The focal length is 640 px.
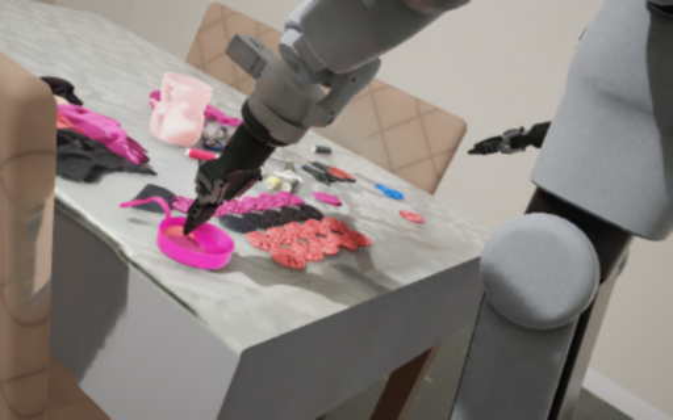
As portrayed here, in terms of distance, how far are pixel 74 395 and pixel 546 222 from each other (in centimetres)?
69.5

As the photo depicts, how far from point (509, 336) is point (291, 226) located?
36.2cm

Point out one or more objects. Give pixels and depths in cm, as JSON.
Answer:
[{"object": "magenta fabric", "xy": [129, 150], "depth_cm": 99.3}, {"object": "pink jar", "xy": [187, 108], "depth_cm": 113.2}, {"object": "black fabric", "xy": [90, 158], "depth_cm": 91.5}, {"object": "magenta container", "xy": [213, 259], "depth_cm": 77.2}]

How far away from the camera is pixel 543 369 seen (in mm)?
811

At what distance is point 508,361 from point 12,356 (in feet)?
2.022

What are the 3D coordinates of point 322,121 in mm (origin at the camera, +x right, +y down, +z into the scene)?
(-15, -94, 676)

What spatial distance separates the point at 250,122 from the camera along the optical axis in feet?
2.267

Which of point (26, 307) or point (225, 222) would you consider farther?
point (225, 222)

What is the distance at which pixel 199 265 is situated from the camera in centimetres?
76.8

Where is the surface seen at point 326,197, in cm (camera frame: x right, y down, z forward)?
(-1.8, -2.3, 117.2)

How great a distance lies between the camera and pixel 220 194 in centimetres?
74.1

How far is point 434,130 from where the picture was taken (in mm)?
1538

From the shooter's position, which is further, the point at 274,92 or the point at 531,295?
the point at 531,295

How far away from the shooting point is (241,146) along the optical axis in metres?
0.714

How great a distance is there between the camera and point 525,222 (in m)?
0.780

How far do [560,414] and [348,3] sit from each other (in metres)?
0.639

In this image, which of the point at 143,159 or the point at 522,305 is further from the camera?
the point at 143,159

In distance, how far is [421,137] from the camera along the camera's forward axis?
1554 millimetres
